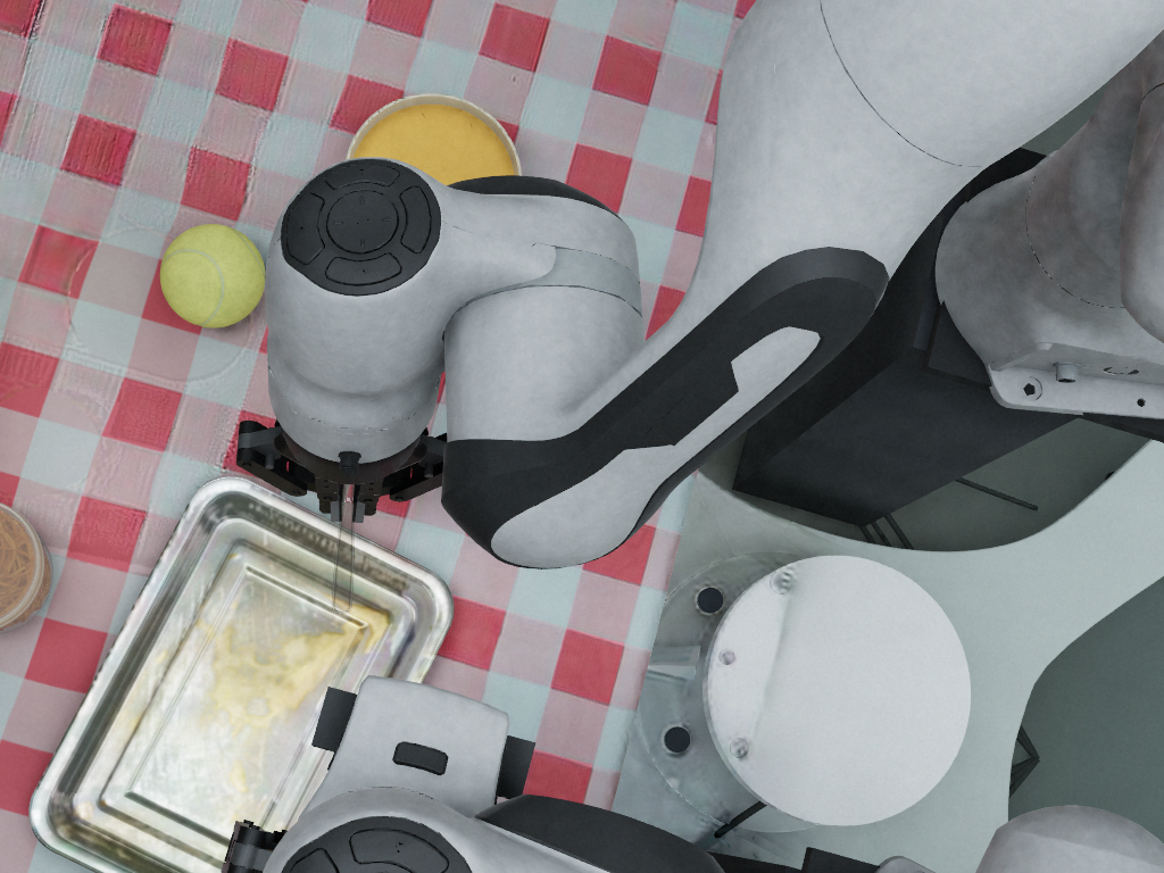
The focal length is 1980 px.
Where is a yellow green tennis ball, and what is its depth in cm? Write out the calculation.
Position in the image: (192, 267)
Endpoints: (212, 224), (212, 327)
Apparent size = 327 - 224 = 103 px
True size ~ 6.5 cm
Distance from the camera = focal length * true size / apparent size = 1980 * 6.5 / 103 = 125.0 cm
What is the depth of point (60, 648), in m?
1.25
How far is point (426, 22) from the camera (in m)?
1.35
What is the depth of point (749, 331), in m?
0.78
